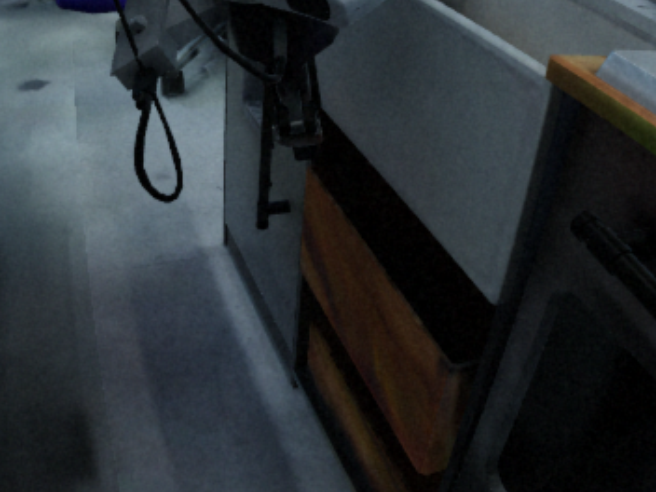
Is pixel (621, 192) nearer to the camera than pixel (479, 340), or the other way round? Pixel (621, 192).
Where along the depth axis is pixel (483, 168), counting from the camera? Approx. 416 millimeters.
Pixel (414, 327) or pixel (552, 105), which one's closer? Pixel (552, 105).
Given pixel (431, 422) and pixel (232, 191), return the one farther from the camera. Pixel (232, 191).
Give me the direct distance from pixel (232, 191) to pixel (621, 192). Approx. 786 millimeters.
Pixel (431, 422) to pixel (483, 168), how far? Approx. 212 millimeters.
